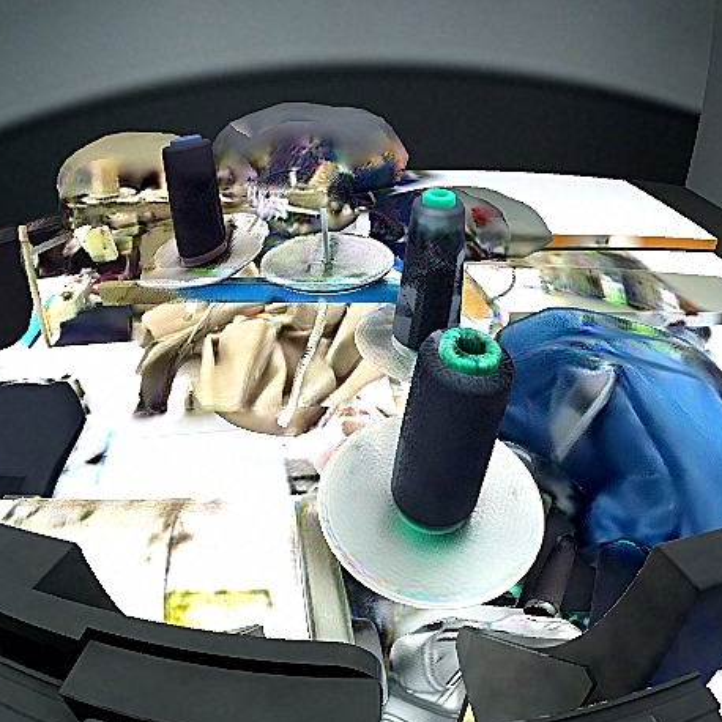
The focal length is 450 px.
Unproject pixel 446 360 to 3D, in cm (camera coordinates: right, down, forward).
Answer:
(3.2, 0.0, 16.5)

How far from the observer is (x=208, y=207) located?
408mm

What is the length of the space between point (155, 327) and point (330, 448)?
1.325ft

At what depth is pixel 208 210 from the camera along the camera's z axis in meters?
0.409

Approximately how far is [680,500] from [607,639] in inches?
15.44

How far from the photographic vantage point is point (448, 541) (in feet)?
0.696

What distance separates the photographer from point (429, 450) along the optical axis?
0.177 meters

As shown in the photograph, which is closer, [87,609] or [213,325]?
[87,609]

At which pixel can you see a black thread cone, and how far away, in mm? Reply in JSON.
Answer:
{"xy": [468, 377], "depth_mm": 161}

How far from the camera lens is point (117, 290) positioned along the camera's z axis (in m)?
0.362

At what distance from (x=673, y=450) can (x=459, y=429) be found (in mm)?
341

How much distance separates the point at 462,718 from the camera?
259 mm

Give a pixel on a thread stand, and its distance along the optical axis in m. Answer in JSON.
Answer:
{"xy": [472, 549], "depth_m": 0.208}

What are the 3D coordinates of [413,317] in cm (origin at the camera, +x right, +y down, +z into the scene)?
(4.1, -3.3, 33.9)

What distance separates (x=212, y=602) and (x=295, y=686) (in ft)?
0.603

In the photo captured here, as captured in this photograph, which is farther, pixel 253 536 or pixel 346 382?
pixel 346 382

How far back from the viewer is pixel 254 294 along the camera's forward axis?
378mm

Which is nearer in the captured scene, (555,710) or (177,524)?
(555,710)

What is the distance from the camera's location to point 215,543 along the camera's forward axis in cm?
21.0
